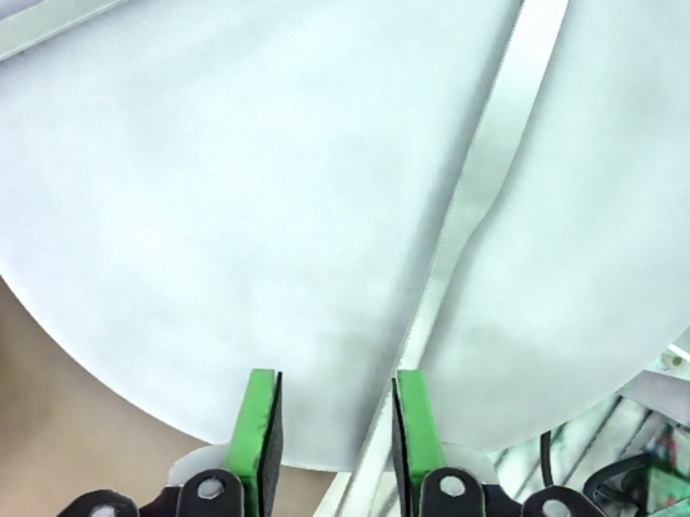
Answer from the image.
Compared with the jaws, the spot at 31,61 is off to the left.
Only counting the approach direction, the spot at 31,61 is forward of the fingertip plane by 2.5 centimeters.
